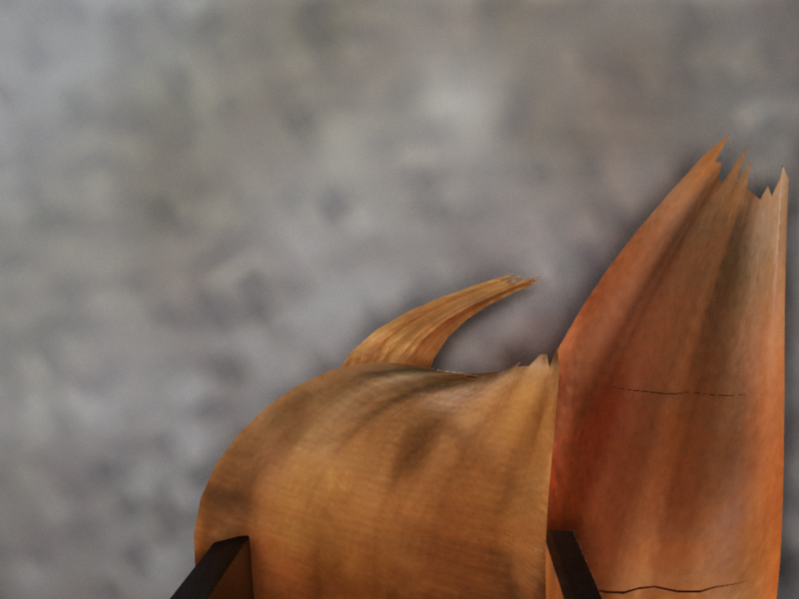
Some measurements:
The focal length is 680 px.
In the eye-in-hand camera, how far vertically is the long pointed husk at pixel 415,338 from the gripper's approach line? No need to be exact.
Up by 5 cm.
